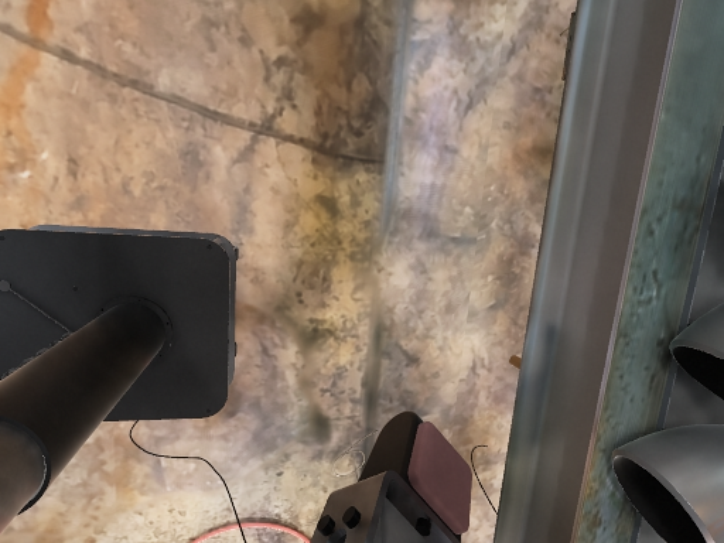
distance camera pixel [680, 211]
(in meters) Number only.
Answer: 0.402
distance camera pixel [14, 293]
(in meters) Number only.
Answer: 1.013
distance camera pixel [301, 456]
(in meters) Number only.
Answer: 1.706
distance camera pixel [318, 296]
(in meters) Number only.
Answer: 1.586
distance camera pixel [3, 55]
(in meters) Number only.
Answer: 1.257
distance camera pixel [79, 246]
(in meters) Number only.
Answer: 1.028
